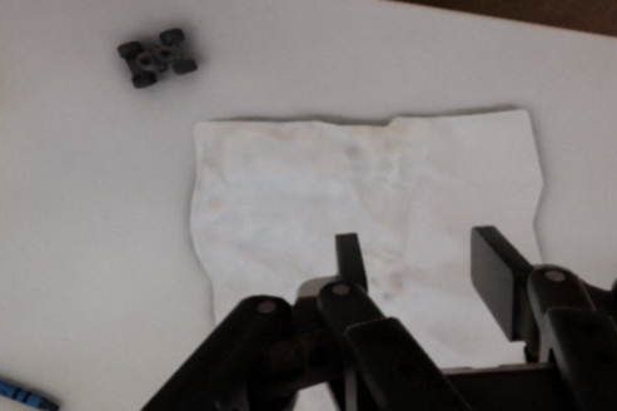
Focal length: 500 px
Please say whether point (35, 392) lies to the right of the robot's hand. nope
Which way is the small black wheeled toy at (140, 79) from the fingertips, left or right, and how far? Roughly 12.9 centimetres to the left for the small black wheeled toy at (140, 79).
Give me the side offset to point (117, 253), measured from the fingertips. About 15.8 centimetres to the left, I think.
How far apart are the fingertips and point (373, 214)? Around 12.7 centimetres to point (373, 214).
Estimate how much forward motion is left before the fingertips draw even with the small black wheeled toy at (140, 79). 12.8 centimetres from the fingertips.
What is the up/down distance the TCP must travel in the tool frame to align with the small black wheeled toy at (140, 79)? Estimate: 5.0 centimetres up.
